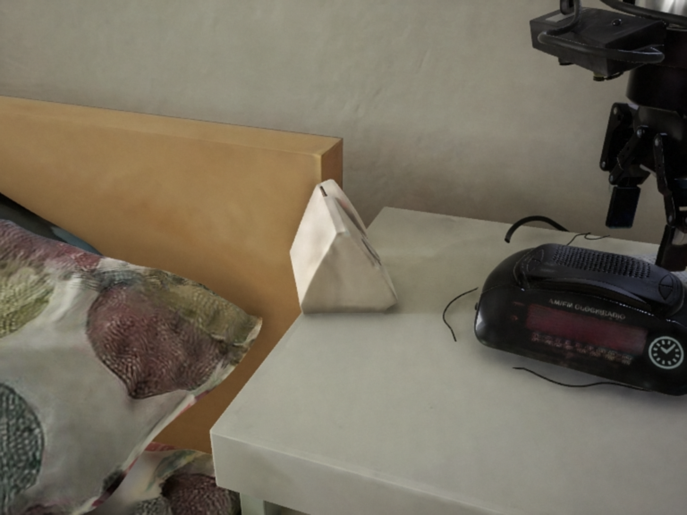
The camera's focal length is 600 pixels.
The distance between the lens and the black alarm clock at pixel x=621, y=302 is 37 cm.
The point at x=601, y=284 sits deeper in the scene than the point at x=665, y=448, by 5 cm.
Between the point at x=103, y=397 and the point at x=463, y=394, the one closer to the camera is the point at x=463, y=394.
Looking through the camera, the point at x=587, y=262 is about 41 cm away.
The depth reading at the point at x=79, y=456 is 42 cm.
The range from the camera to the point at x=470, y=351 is 41 cm.
